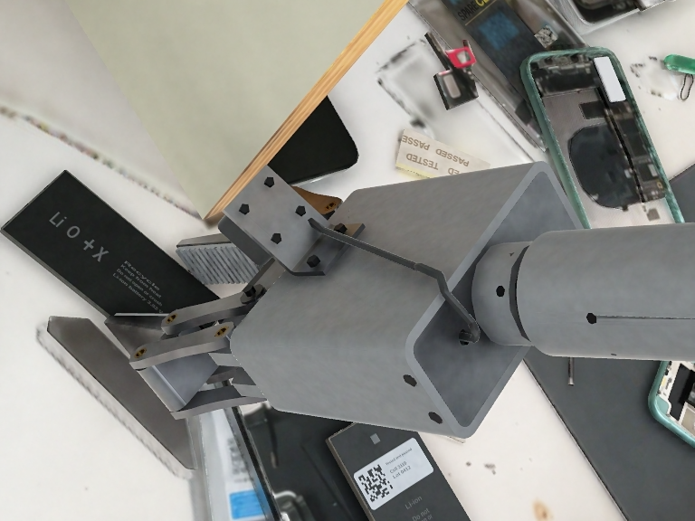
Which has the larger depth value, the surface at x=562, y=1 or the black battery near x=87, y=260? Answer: the surface at x=562, y=1
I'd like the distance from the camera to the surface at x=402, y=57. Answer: 0.646 metres
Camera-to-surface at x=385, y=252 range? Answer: 0.380 metres
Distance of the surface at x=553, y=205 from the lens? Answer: 0.392 metres
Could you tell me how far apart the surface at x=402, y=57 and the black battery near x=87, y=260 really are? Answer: 0.230 metres
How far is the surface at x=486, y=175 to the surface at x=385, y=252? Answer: 0.049 metres
